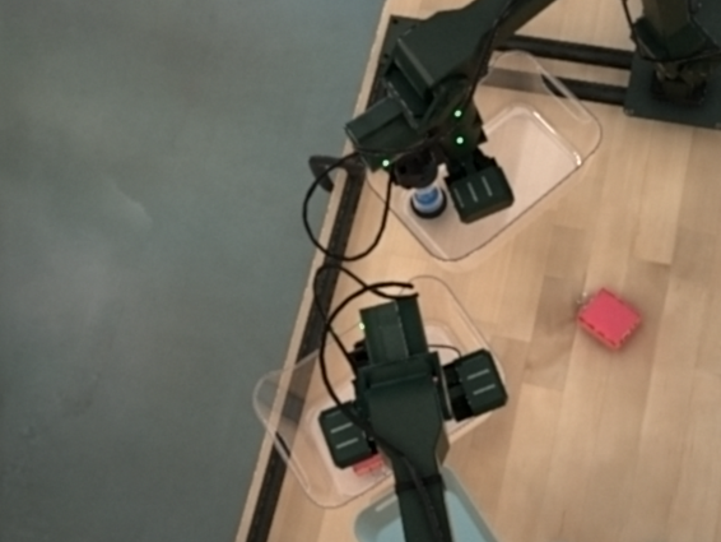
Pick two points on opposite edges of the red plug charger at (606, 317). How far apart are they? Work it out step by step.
Real size ≈ 5.8 cm
Endpoints: (588, 303), (629, 334)
Size in the image = √((629 − 588)² + (334 − 303)²) = 51 px
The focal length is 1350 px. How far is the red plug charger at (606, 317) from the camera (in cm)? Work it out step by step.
Depth = focal length × real size / size in the image = 1350 × 5.8 / 51 = 153.5 cm
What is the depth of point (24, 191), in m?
2.629
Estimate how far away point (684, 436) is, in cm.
151.5
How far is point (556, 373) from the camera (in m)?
1.564
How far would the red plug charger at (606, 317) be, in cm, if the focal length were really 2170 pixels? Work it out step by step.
Depth = focal length × real size / size in the image = 2170 × 5.8 / 51 = 246.8 cm
